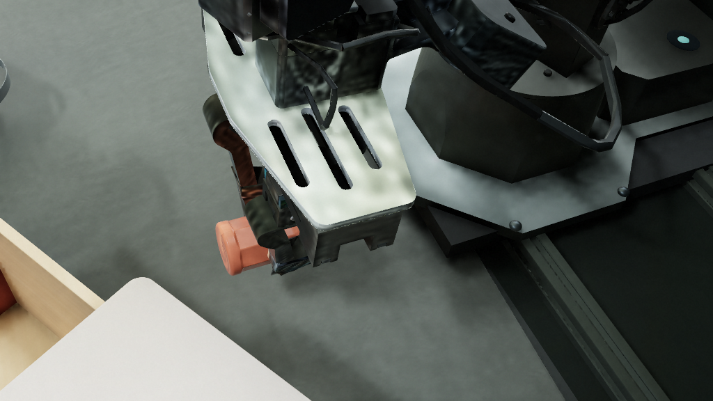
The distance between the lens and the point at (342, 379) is 16.0in.
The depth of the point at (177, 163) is 19.5in.
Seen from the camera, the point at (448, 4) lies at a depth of 11.6in.
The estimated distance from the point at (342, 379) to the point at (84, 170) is 9.0in.
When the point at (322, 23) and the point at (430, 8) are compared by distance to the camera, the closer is the point at (322, 23).
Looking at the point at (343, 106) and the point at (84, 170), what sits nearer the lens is the point at (343, 106).
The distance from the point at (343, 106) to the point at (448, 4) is 2.4in.
